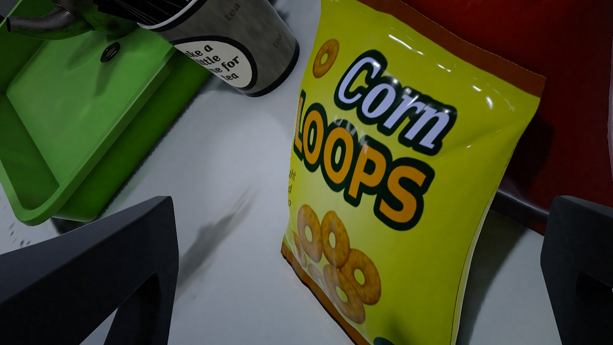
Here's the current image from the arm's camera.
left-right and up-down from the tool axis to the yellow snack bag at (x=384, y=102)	1.8 centimeters right, then 2.5 centimeters down
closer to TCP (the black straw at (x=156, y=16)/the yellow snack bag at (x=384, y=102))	The yellow snack bag
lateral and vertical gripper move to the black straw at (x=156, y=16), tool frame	9.4 centimeters left, then 3.4 centimeters down
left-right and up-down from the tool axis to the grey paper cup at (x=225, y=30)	5.7 centimeters left, then 4.6 centimeters down
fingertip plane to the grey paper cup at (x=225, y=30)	27.9 centimeters
